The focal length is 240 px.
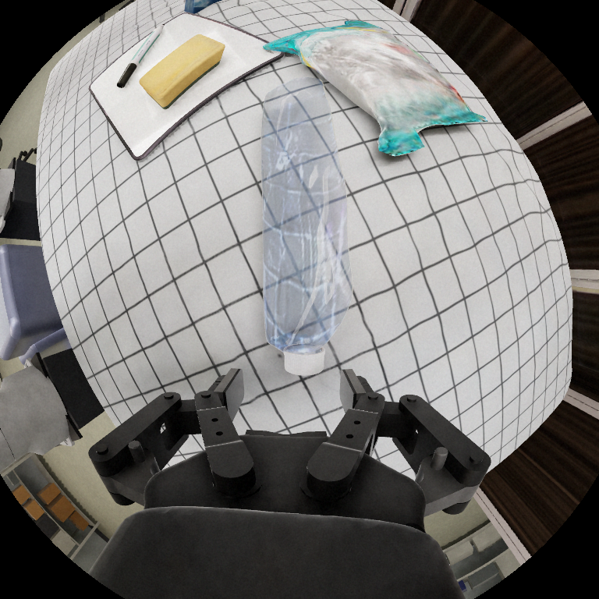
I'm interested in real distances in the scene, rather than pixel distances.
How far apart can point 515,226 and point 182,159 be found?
1.307 feet

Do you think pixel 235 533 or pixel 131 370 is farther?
pixel 131 370

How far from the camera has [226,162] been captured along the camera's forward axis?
0.203m

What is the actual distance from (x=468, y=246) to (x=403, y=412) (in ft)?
0.677

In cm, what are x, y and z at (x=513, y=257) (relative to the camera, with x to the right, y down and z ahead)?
(26.2, -5.1, 20.6)

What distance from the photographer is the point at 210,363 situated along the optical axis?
22.2cm

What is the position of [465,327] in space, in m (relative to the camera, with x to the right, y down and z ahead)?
(0.181, 0.031, 0.216)

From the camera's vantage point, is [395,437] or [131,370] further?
[131,370]

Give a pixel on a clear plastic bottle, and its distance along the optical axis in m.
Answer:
(304, 264), 0.171 m

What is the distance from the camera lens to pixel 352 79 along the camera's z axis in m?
0.159

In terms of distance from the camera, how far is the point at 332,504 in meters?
0.046

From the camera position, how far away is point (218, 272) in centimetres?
21.3

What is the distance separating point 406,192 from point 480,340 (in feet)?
0.603

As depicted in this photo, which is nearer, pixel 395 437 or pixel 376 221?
pixel 395 437

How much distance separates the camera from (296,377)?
22.2 cm

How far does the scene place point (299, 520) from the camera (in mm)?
22

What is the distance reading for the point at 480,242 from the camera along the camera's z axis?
0.206 meters

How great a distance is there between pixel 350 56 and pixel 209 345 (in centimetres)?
32.7
